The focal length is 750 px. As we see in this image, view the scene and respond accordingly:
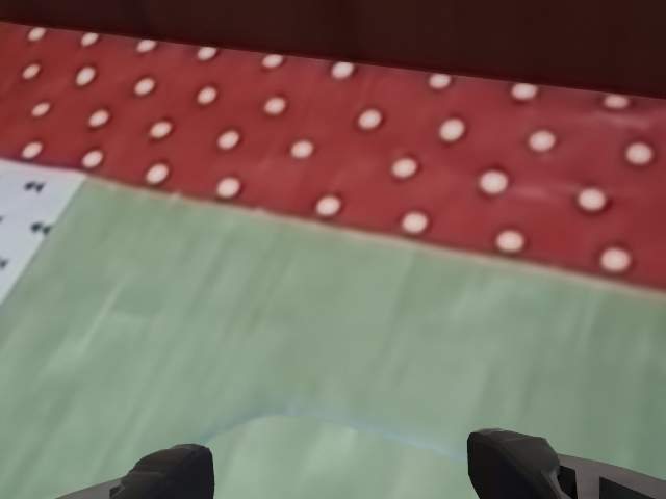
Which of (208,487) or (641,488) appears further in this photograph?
(208,487)

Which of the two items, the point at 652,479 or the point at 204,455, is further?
the point at 204,455

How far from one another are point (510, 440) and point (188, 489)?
0.151 feet

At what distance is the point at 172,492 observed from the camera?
99 millimetres

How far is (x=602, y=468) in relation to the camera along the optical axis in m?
0.09

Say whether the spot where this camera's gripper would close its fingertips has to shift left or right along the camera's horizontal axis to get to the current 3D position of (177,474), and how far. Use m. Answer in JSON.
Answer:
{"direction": "left", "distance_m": 0.021}

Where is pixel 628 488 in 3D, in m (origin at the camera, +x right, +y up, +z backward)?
(0.034, -0.027, -0.085)

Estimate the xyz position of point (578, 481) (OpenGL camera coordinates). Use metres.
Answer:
(0.029, -0.028, -0.089)

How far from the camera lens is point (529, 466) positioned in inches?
3.70

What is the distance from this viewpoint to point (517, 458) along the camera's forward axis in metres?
0.10

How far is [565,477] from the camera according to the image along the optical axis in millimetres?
96

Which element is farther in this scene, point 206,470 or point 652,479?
point 206,470

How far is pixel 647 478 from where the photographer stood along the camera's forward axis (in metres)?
0.09

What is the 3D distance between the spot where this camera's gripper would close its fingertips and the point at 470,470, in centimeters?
2.3

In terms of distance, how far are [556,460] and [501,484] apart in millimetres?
12

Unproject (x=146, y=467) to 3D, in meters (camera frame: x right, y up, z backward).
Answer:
(-0.025, -0.030, -0.101)

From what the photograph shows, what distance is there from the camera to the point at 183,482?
0.10 metres

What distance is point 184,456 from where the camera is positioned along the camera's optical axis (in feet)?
0.35

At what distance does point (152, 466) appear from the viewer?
0.10 metres

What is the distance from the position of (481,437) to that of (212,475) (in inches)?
1.68

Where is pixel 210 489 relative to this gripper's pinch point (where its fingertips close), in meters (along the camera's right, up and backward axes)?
(-0.019, 0.002, 0.000)
